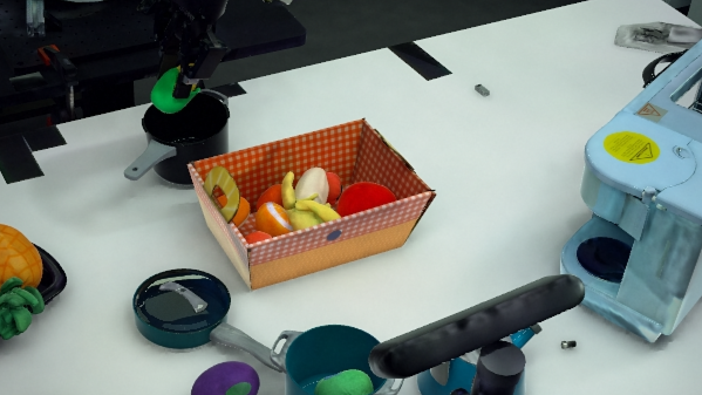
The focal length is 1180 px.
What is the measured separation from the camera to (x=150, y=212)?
1.565 meters

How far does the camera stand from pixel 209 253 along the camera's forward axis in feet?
4.953

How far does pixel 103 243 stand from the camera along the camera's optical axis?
1.509 m

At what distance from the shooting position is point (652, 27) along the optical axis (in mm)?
2074

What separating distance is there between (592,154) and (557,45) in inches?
25.56

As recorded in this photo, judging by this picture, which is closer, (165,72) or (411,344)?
(411,344)

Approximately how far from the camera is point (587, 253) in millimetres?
1501

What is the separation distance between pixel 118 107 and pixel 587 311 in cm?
84.5

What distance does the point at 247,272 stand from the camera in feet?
4.684

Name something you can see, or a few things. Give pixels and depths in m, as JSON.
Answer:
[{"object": "pineapple toy", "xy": [20, 257], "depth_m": 1.363}, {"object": "small pan", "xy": [216, 334], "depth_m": 1.366}, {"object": "round pan", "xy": [163, 307], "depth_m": 1.375}]

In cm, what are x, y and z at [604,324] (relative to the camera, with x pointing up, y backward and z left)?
(-15.7, -146.7, -31.4)

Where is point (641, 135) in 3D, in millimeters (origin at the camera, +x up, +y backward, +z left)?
(75, -1426, -351)

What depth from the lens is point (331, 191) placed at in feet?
5.109

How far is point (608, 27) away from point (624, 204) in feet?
2.529

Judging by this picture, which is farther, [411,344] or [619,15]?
[619,15]

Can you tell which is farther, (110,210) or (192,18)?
(110,210)

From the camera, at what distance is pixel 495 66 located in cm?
193.2

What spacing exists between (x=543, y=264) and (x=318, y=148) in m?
0.334
